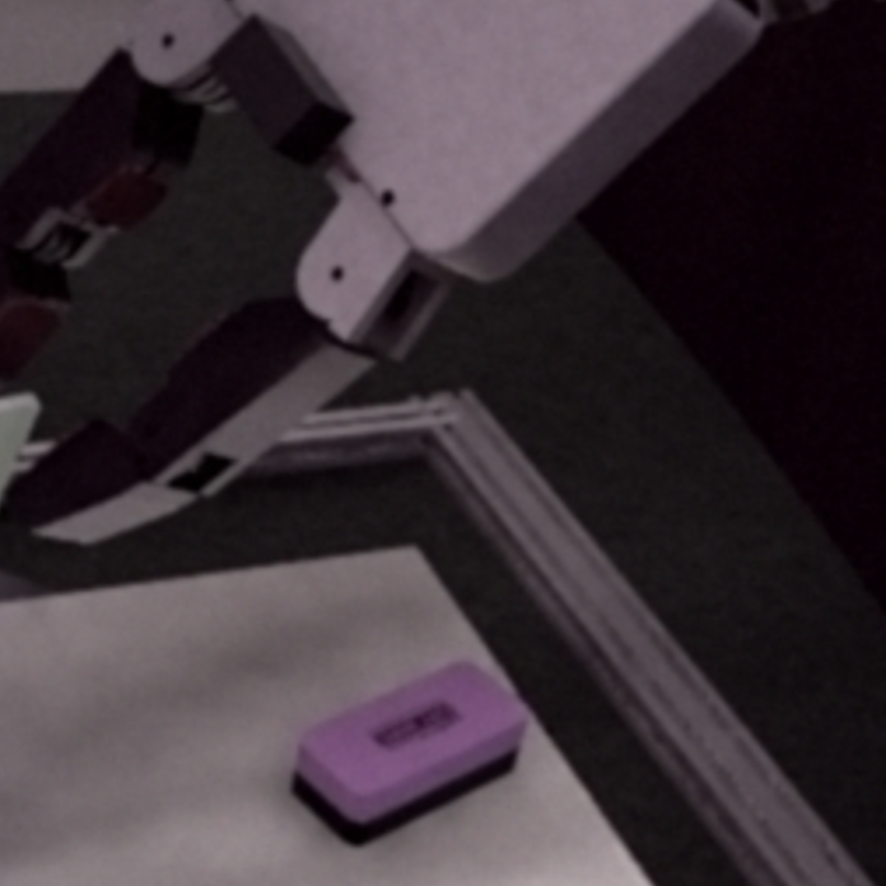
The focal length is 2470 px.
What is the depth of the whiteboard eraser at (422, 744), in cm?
115.7
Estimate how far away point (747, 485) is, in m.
2.543
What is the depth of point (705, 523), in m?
2.470
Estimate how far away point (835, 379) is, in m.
2.464
